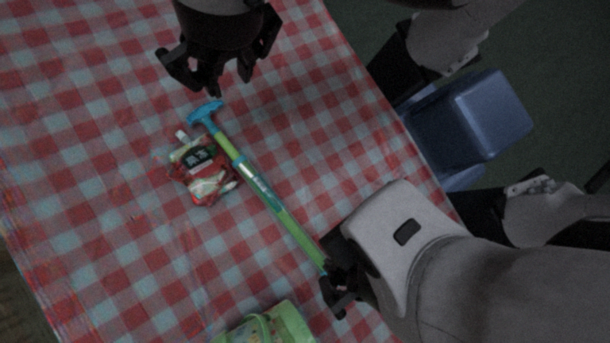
(1) please estimate depth for the green toy water pump at <282, 217>
[cm] Digits only.
Solution: 42.7
(2) What is the distance between the red pouch at <194, 159> and the green toy water pump at <282, 217>, measured point to point (cm)? Digits only.
Solution: 18.2
(3) Roughly how much farther back than pixel <491, 322> is pixel <391, 183> (cm)? Digits only.
Solution: 8.3
(4) Can you tell how far the red pouch at <194, 159> is from the camera (cm)? Digits only.
Solution: 40.7
(5) Find the depth of pixel <178, 11>. [cm] Digits only.
Solution: 18.6
(6) For this image, is pixel <395, 36> less than 40 centimetres away from the camera?
Solution: no
